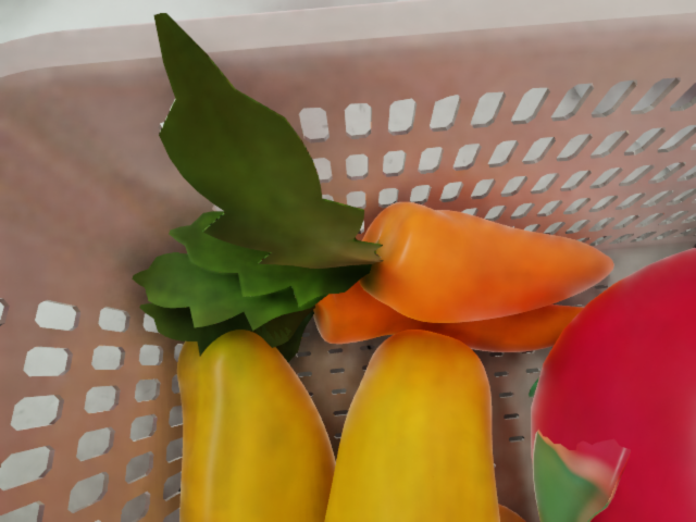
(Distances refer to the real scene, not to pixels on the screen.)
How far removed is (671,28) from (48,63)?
121 millimetres

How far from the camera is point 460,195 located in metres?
0.10

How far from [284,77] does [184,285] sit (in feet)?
0.19

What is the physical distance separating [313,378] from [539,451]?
8.7 cm

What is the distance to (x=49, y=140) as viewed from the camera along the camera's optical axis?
2.40 inches

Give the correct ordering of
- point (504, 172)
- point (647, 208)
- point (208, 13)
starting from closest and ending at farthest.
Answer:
point (504, 172) → point (647, 208) → point (208, 13)

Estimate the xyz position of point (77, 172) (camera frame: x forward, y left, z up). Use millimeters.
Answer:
(68, 65, 21)

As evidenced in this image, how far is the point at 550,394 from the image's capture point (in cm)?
8.3

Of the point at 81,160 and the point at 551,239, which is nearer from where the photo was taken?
the point at 81,160

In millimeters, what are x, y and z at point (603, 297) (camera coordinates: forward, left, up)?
(87, -78, -11)

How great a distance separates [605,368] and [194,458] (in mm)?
112

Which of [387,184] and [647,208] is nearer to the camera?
[387,184]

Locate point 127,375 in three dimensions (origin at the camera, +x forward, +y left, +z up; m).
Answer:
(0.083, 0.065, -0.034)

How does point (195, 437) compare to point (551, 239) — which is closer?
point (195, 437)

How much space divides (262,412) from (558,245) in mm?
115

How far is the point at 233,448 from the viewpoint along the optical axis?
0.08 m

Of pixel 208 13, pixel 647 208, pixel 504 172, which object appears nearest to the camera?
pixel 504 172

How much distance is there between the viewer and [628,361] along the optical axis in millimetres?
68

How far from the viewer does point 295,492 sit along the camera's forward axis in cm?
8.5

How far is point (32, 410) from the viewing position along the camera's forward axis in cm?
13.2

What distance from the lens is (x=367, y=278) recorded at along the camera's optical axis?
0.08m

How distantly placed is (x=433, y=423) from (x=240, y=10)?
0.918 ft

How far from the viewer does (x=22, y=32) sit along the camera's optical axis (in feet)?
0.66
